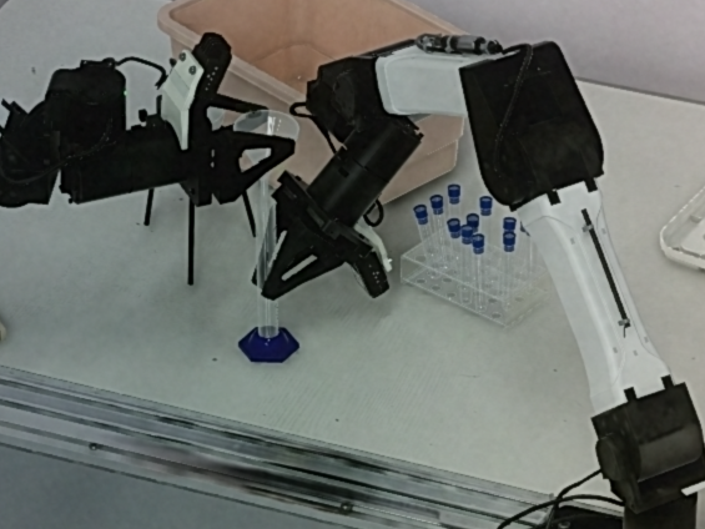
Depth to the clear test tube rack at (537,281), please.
Maybe 3.60 meters.

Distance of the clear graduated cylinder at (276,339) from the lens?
3.55 meters.

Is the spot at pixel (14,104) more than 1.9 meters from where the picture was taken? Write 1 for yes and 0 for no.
1

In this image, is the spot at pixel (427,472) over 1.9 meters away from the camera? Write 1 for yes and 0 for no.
1

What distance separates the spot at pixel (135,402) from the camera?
It's about 3.50 meters away.

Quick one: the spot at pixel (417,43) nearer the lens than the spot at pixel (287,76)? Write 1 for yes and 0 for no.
1

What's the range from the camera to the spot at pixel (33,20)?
The camera is 4.09 meters from the spot at pixel (33,20).

